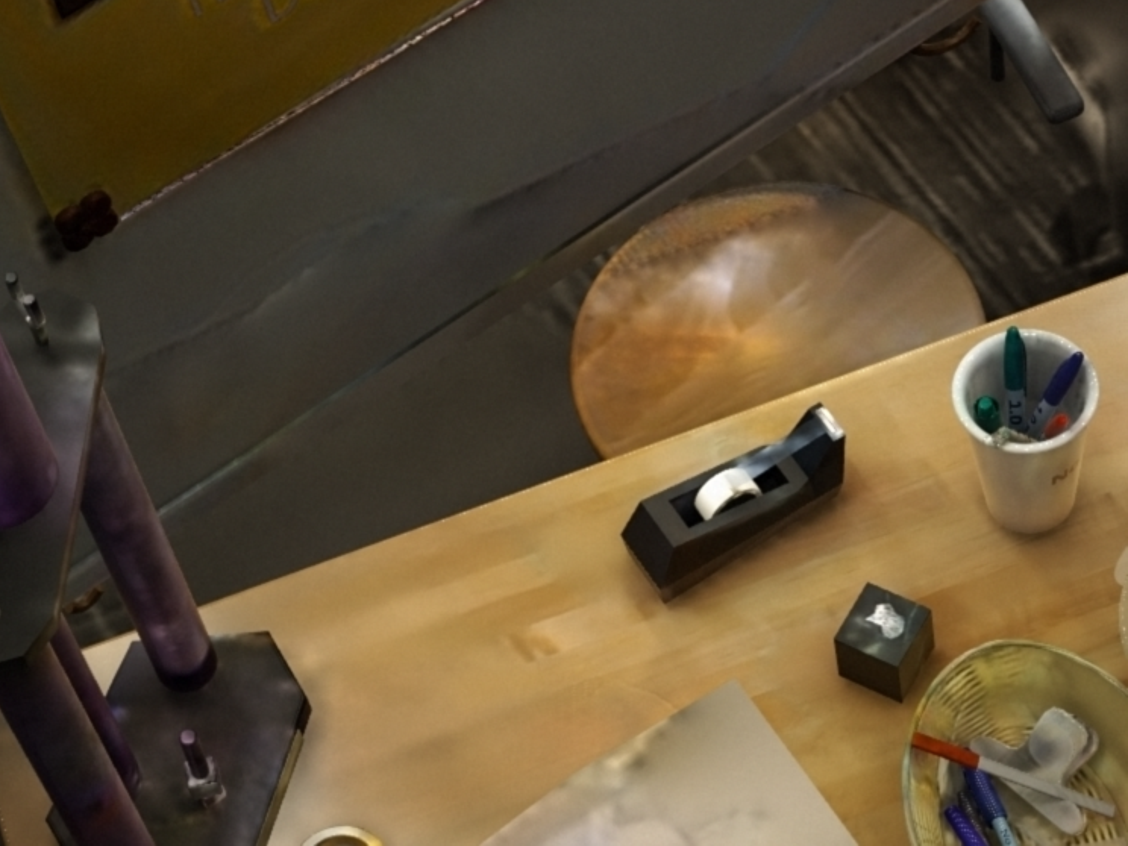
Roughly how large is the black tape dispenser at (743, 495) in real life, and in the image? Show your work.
True size ≈ 16.2 cm
Edge pixels: (635, 563), (844, 432)
Apparent size = √((844 - 635)² + (563 - 432)²) = 247 px
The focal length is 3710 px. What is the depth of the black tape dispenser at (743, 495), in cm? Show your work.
Distance from the camera = focal length × true size / apparent size = 3710 × 16.2 / 247 = 243.3 cm
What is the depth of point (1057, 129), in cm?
377.5
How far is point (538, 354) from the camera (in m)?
3.739
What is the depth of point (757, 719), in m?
2.399
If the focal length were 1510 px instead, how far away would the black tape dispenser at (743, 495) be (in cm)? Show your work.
Distance from the camera = focal length × true size / apparent size = 1510 × 16.2 / 247 = 99.0 cm
